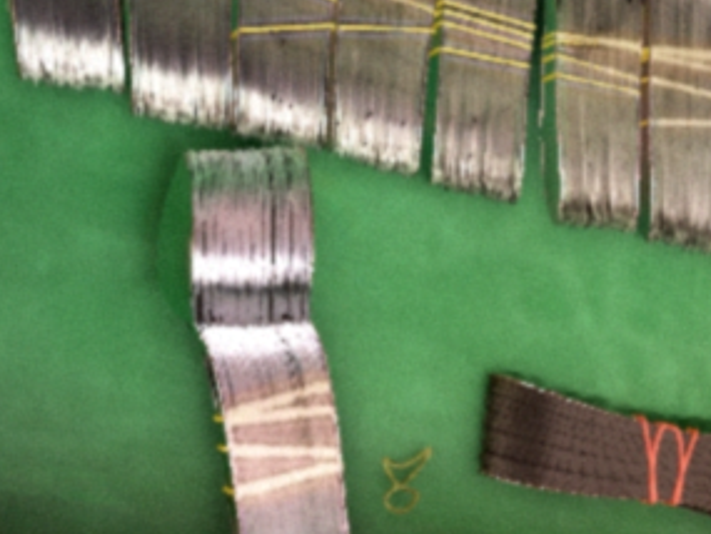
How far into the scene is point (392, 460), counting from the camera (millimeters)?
roughly 458 mm

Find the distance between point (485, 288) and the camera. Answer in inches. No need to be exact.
roughly 19 in

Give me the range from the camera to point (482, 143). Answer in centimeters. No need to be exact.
roughly 47 cm

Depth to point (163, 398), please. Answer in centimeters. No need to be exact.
roughly 43 cm

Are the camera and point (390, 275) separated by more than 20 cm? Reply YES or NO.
YES

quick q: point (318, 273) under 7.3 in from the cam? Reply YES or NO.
NO

